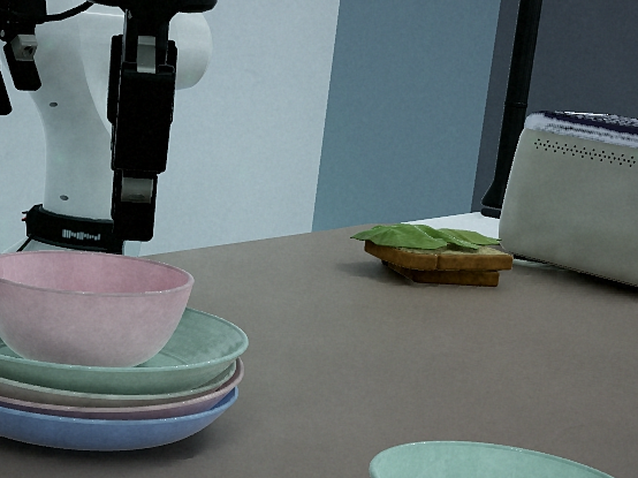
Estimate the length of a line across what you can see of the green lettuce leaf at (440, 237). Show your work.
Real size ≈ 16.0 cm
Edges: (360, 231), (499, 243)
Size in pixels = √((499 − 360)² + (243 − 231)²) = 140 px
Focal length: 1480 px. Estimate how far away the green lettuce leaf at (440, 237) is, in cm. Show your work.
Depth = focal length × real size ÷ size in pixels = 1480 × 16.0 ÷ 140 = 169.1 cm
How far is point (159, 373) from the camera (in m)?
0.846
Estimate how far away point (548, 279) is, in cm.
167.3
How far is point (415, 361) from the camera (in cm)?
120.2
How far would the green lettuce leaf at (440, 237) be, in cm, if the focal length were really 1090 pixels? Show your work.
Depth = focal length × real size ÷ size in pixels = 1090 × 16.0 ÷ 140 = 124.6 cm
